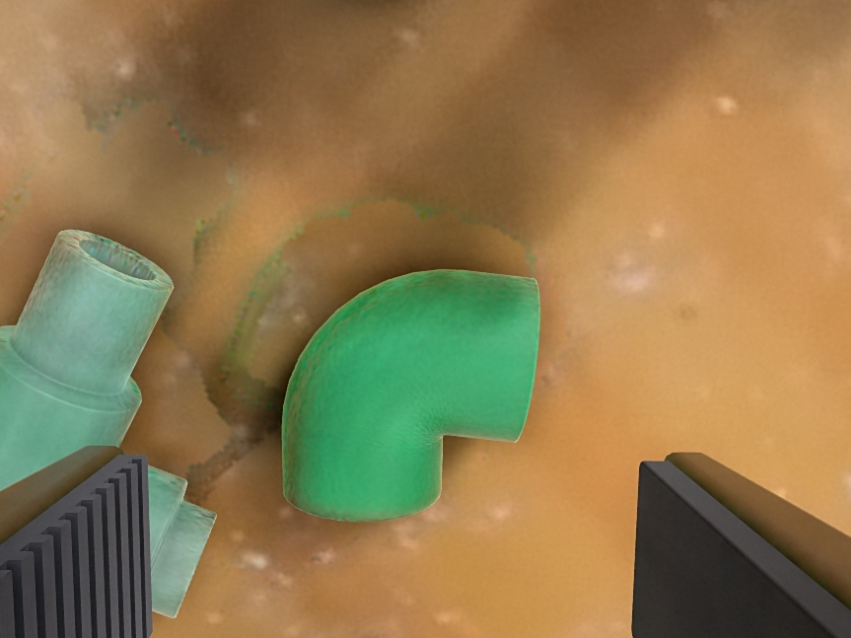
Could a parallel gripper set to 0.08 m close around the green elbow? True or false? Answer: true
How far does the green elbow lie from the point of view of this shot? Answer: 0.151 m
